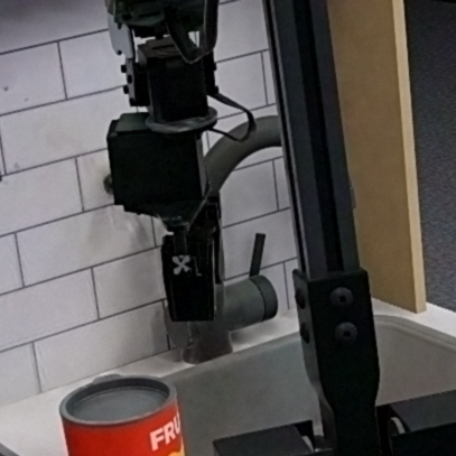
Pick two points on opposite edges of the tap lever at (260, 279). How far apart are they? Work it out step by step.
Actual span ≈ 5.1 cm
Endpoints: (254, 246), (268, 320)
Span in pixels = √((268 - 254)² + (320 - 246)²) = 75 px
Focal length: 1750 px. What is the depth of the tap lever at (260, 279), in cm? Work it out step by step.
Distance from the camera = focal length × actual span / span in pixels = 1750 × 5.1 / 75 = 119.0 cm
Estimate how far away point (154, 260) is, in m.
1.166
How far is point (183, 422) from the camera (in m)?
1.137
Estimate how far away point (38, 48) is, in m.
1.082
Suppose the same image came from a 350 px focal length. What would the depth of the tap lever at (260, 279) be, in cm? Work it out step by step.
Distance from the camera = focal length × actual span / span in pixels = 350 × 5.1 / 75 = 23.8 cm
